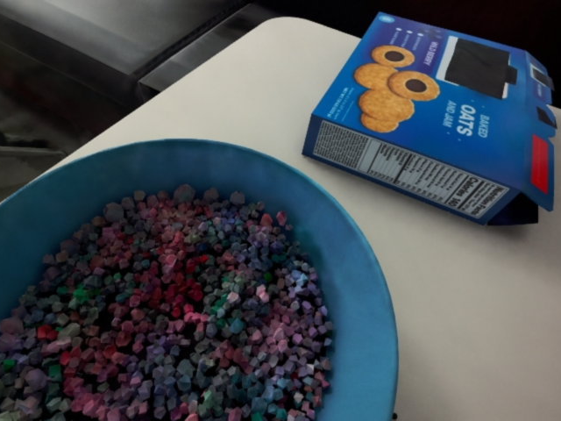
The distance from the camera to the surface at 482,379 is 0.185 m.
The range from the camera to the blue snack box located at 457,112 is 0.255 m.
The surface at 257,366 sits 0.140 m from the camera.
